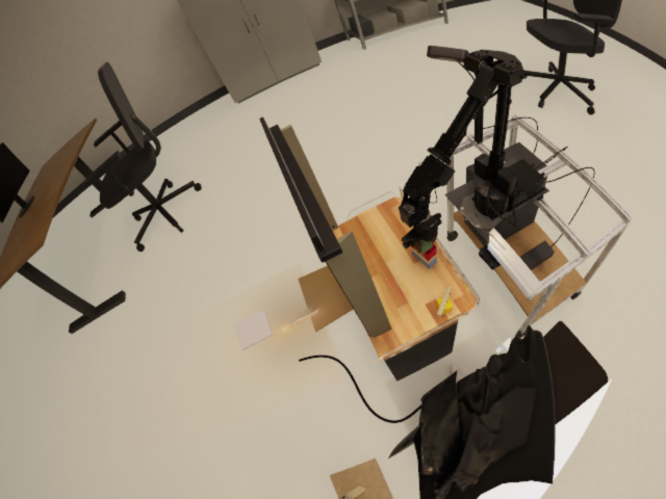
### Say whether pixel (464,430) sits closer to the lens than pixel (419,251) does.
Yep.

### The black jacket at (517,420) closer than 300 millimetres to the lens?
Nope.

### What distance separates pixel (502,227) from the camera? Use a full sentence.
From the look of it, pixel (502,227) is 1035 millimetres from the camera.

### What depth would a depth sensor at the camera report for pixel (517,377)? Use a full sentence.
Pixel (517,377) has a depth from the camera of 561 millimetres.

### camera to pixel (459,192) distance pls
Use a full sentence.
From where the picture was taken, pixel (459,192) is about 799 millimetres away.

